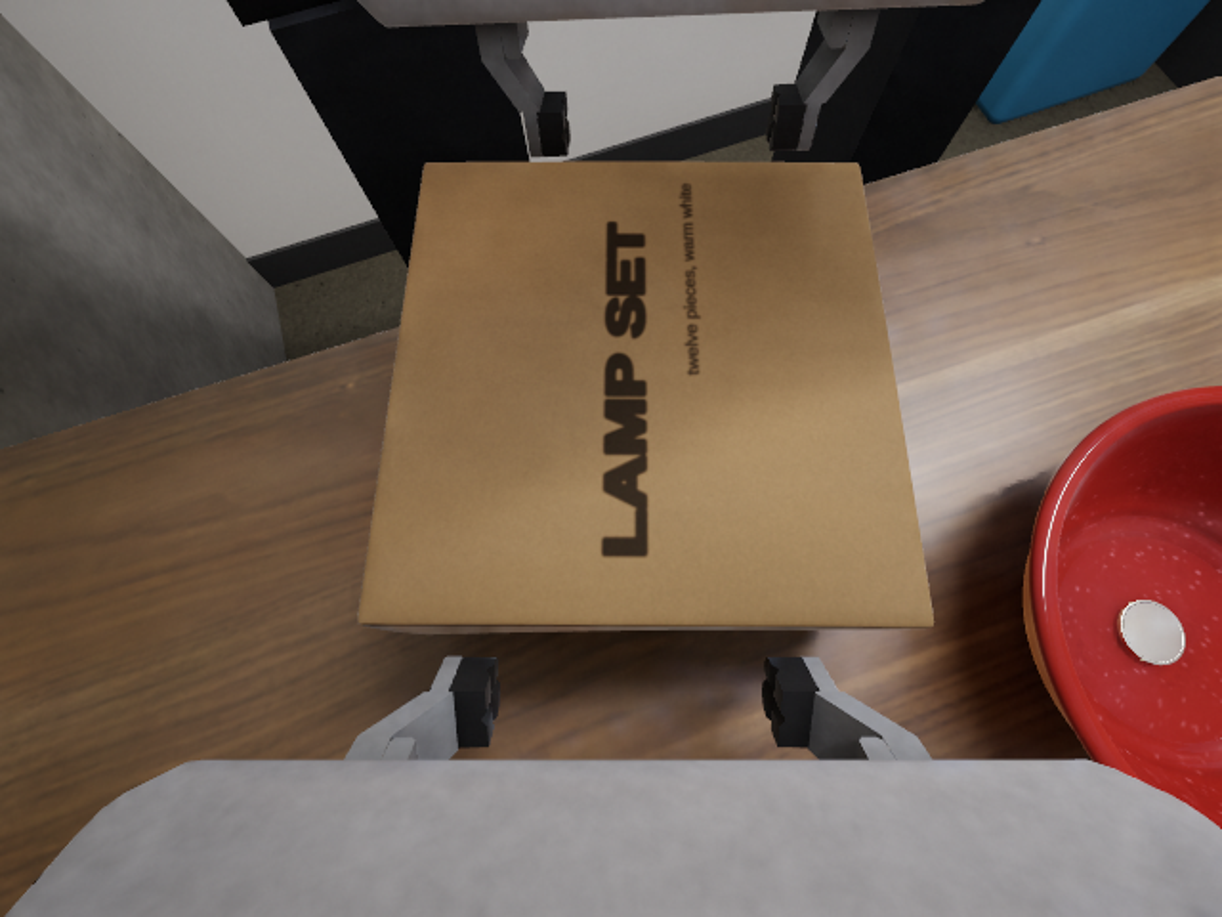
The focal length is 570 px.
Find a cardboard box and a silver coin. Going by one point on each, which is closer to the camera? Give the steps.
Cardboard box: pixel (743, 371), depth ≈ 16.9 cm
Silver coin: pixel (1150, 623), depth ≈ 22.2 cm
Comparison: 16.9 < 22.2
Closer: cardboard box
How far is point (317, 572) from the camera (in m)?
0.241
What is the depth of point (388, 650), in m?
0.231
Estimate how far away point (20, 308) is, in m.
0.630
